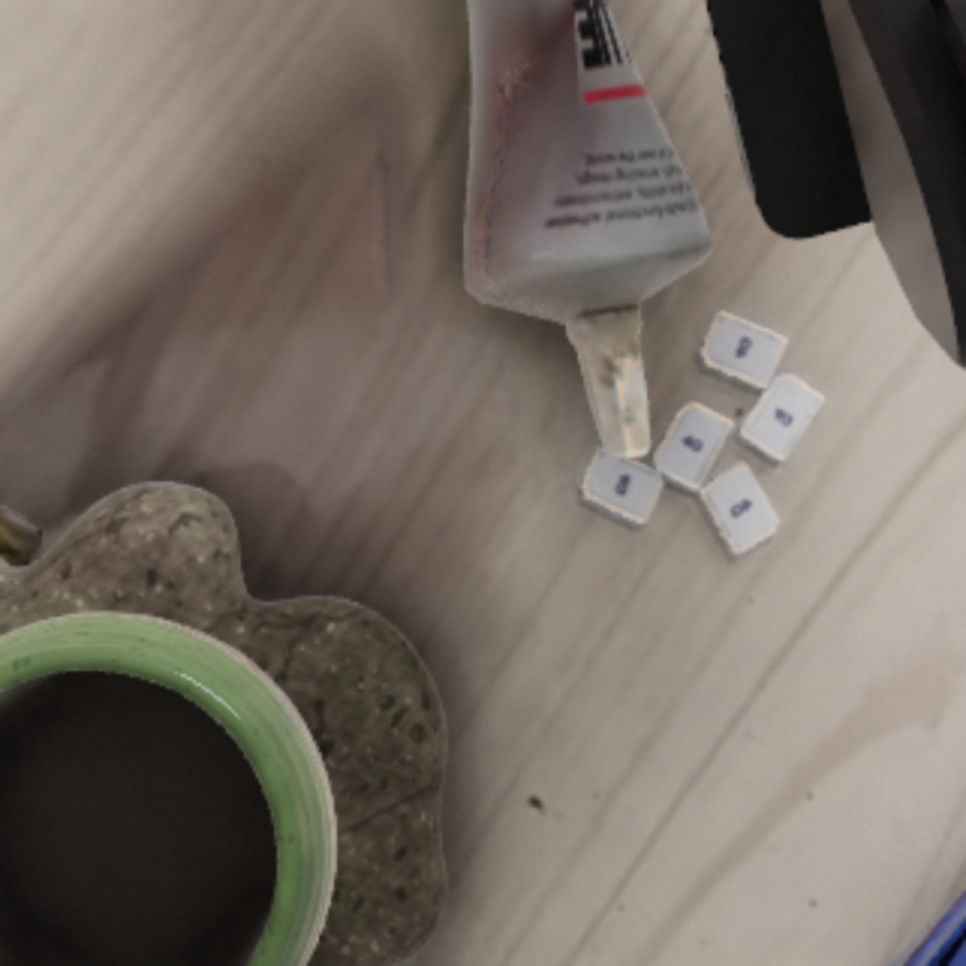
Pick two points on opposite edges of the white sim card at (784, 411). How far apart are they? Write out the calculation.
Real size ~ 1.3 cm
Endpoints: (758, 448), (805, 382)
Size in pixels = sqrt((805 - 758)**2 + (448 - 382)**2) = 81 px
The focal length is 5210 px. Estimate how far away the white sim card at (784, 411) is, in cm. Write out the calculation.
Distance = focal length * real size / size in pixels = 5210 * 1.3 / 81 = 83.6 cm
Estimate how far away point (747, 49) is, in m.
0.714
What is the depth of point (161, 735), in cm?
78.2
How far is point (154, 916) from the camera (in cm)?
78.0
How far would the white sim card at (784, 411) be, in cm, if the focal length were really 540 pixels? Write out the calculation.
Distance = focal length * real size / size in pixels = 540 * 1.3 / 81 = 8.7 cm
